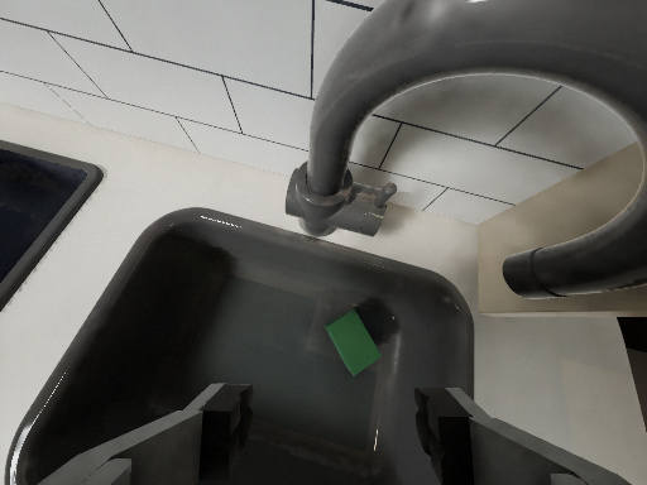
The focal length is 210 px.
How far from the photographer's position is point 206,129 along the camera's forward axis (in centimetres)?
14.8

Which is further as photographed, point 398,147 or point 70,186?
point 70,186

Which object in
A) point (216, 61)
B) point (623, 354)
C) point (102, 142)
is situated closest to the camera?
point (216, 61)

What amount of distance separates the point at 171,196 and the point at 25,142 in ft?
0.438

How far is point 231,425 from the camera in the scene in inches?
2.37

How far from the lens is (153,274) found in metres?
0.149

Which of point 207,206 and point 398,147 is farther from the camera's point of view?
point 207,206

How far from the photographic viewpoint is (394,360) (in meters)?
0.183

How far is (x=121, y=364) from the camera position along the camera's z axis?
0.140 meters

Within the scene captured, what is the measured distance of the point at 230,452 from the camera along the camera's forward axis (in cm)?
5.9

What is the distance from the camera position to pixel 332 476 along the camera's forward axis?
0.494ft

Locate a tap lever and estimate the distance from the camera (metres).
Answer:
[373, 217], 0.125 metres

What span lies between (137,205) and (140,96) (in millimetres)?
74

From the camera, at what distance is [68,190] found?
15.3 cm

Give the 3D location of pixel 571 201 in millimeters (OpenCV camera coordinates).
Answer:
(129, -21, 107)

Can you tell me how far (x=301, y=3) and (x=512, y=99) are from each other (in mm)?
92

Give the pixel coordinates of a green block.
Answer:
(354, 340)

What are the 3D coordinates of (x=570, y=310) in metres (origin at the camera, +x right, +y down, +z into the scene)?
(0.115, 0.032, 0.096)

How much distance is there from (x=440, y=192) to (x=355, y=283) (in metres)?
0.097
